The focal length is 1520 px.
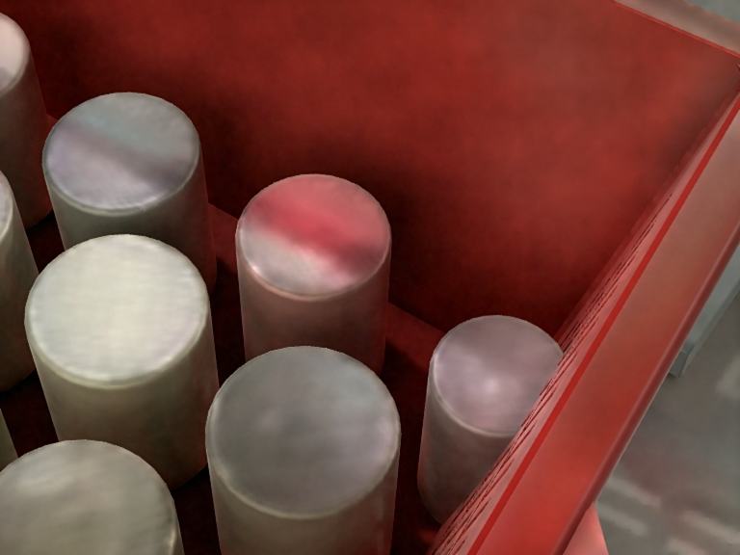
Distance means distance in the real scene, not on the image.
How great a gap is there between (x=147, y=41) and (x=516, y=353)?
7.17 inches

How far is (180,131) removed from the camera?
1.633 ft

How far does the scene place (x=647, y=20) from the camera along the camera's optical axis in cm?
43.7

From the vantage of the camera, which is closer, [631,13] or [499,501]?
[499,501]

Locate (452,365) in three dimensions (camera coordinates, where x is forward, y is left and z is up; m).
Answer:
(0.451, -0.024, -0.026)

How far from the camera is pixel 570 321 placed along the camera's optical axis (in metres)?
0.510

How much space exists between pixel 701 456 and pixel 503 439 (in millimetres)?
116

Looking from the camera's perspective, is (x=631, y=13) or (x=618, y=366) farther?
(x=631, y=13)

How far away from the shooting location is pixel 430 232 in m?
0.522

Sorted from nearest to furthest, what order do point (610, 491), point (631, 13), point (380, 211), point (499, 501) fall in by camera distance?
point (499, 501)
point (631, 13)
point (380, 211)
point (610, 491)

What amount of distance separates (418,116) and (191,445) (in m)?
0.130

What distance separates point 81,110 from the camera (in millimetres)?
502

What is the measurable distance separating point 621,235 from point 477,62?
0.072m

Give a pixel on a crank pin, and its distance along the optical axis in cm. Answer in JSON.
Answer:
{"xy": [289, 456], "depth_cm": 43.1}

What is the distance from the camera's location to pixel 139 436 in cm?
47.0

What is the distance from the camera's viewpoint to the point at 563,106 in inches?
18.38

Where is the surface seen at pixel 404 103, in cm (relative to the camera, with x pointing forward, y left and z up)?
(49.6, -1.1, 5.7)

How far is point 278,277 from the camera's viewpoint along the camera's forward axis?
0.465 metres
